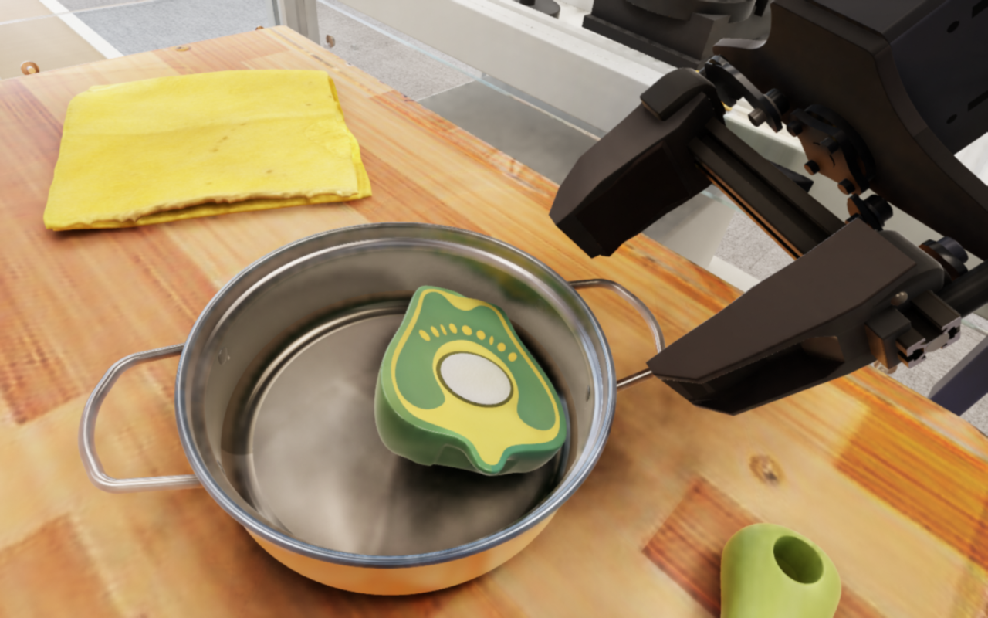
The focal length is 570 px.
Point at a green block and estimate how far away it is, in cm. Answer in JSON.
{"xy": [469, 394], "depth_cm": 13.5}
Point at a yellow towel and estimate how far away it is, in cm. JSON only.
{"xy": [200, 140], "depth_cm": 23.6}
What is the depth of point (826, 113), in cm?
12.5
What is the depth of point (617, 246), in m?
0.170
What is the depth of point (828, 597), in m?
0.118
